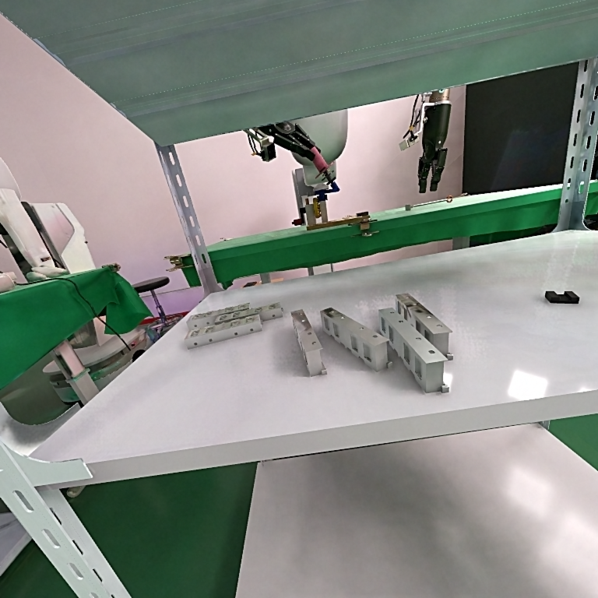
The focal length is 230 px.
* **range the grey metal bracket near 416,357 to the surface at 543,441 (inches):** 37.4
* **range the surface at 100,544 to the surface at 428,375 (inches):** 47.3
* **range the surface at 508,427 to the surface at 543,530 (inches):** 12.2
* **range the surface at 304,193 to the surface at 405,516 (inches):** 68.1
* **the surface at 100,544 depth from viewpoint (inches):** 29.7
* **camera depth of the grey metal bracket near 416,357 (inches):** 8.0
